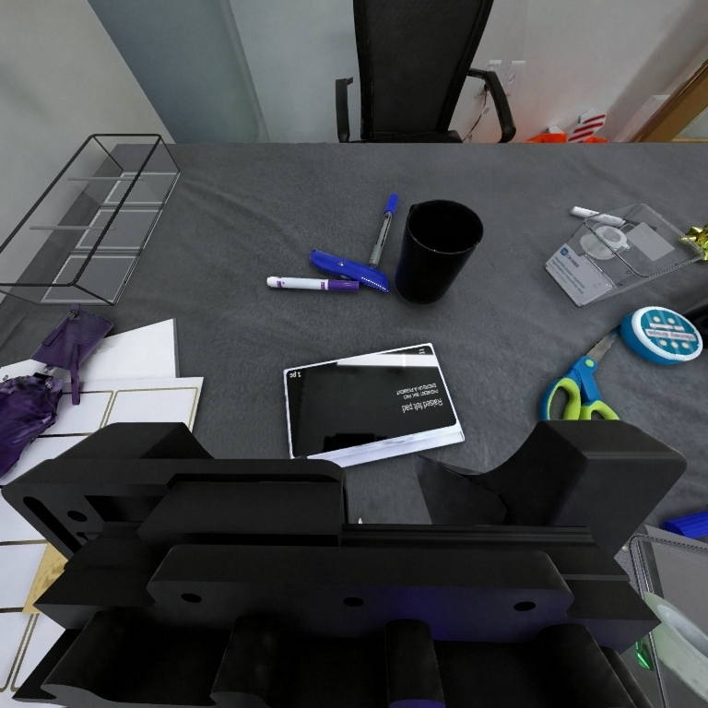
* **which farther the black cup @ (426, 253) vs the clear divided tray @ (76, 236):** The clear divided tray
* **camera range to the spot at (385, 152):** 460 millimeters
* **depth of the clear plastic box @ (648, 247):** 290 millimeters
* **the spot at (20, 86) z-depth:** 343 millimeters
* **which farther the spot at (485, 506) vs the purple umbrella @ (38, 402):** The purple umbrella @ (38, 402)
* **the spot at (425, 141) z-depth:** 923 millimeters
